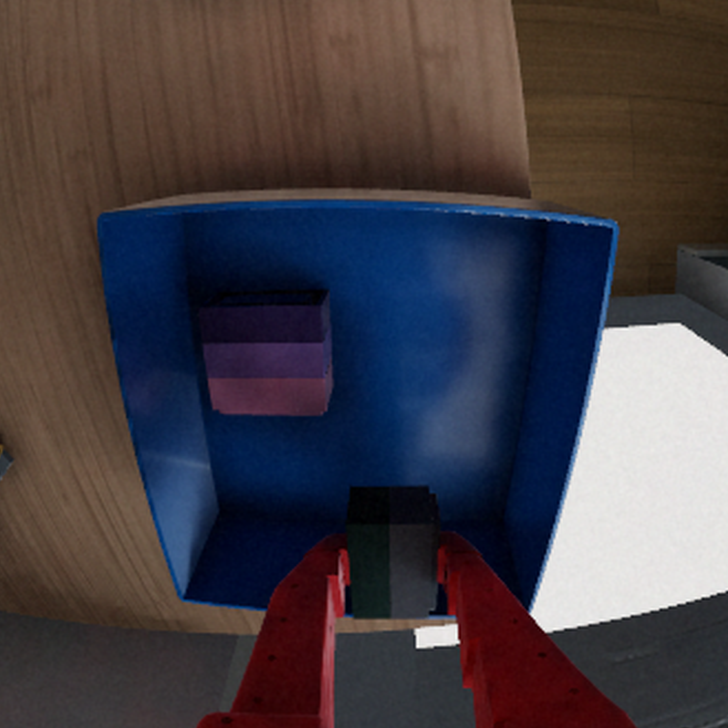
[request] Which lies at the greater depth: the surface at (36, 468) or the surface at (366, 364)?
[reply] the surface at (36, 468)
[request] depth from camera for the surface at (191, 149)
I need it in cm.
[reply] around 12.4cm
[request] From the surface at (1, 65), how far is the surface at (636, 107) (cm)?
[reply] around 92.6cm
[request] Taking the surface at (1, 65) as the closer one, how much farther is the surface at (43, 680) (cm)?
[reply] around 6.0cm
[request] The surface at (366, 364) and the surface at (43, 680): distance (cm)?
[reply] around 21.6cm
